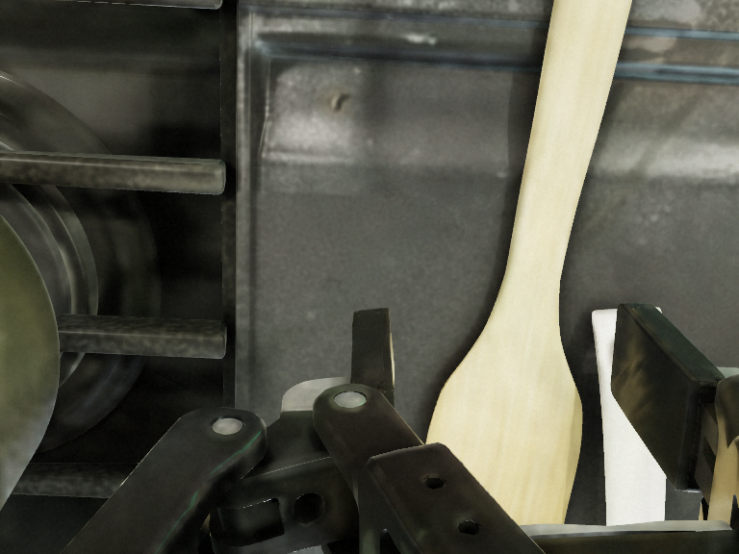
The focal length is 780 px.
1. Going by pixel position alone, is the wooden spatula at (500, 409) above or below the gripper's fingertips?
Below
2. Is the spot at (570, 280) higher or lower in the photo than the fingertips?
Higher
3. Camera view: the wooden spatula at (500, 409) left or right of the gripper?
Right
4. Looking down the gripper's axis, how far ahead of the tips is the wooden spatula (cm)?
Roughly 9.7 cm
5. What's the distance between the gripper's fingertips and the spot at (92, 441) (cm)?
Roughly 24.2 cm
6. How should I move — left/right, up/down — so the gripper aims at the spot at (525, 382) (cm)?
Right by 3.2 cm / down by 6.0 cm
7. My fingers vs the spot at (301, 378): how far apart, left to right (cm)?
Left by 5.0 cm
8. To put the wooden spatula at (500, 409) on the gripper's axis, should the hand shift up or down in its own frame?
Down
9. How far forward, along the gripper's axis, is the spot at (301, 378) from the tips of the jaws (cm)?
Roughly 10.7 cm
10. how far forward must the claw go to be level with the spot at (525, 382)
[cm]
Roughly 9.8 cm
